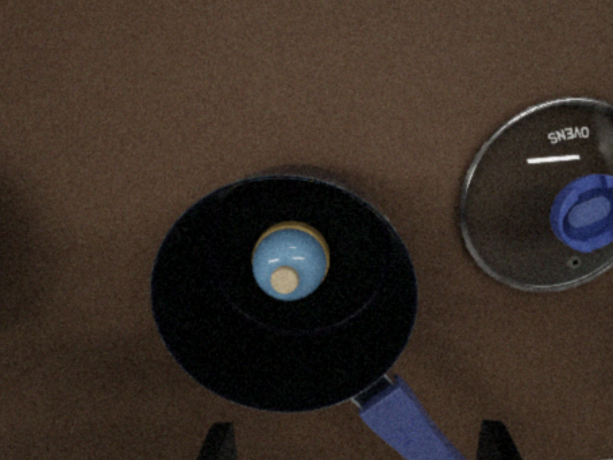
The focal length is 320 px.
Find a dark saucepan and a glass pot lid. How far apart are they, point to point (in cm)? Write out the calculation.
Dark saucepan: pixel (261, 358), depth: about 26.1 cm
Glass pot lid: pixel (536, 203), depth: about 25.1 cm
Difference in the image plane: about 25.6 cm
Depth difference = 26.1 - 25.1 = 1.0 cm
Total distance = sqrt(difference in the image plane^2 + depth difference^2) = sqrt(25.6^2 + 1.0^2) = 25.6 cm
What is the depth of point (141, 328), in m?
0.296
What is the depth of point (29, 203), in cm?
26.4
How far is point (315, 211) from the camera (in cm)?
26.9
